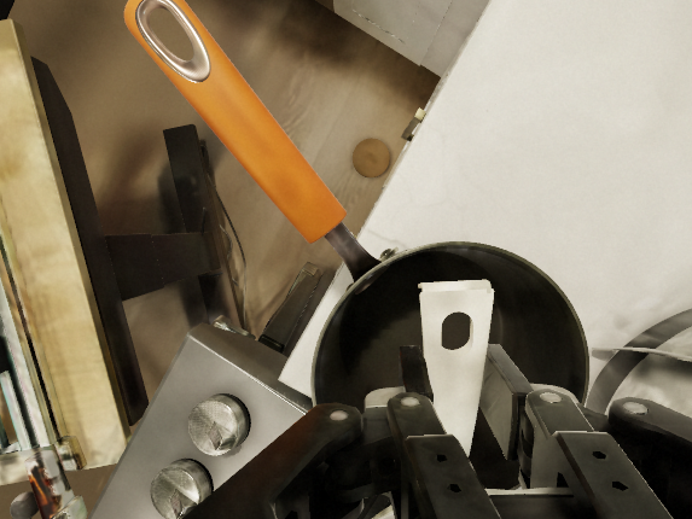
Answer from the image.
the surface at (15,385) or the range knob @ (226,417) farther away: the surface at (15,385)
the surface at (80,191) range from camera: 65.8 centimeters
depth at the surface at (123,508): 43.8 centimeters
the surface at (35,308) vs the dark rectangular block @ (304,287) farther: the dark rectangular block @ (304,287)
the range knob @ (226,417) / the dark rectangular block @ (304,287) distance: 52.8 centimeters
the surface at (599,332) camera range: 40.1 centimeters
camera-to-surface at (296,361) distance: 40.8 centimeters
camera-to-surface at (408,112) distance: 128.1 centimeters
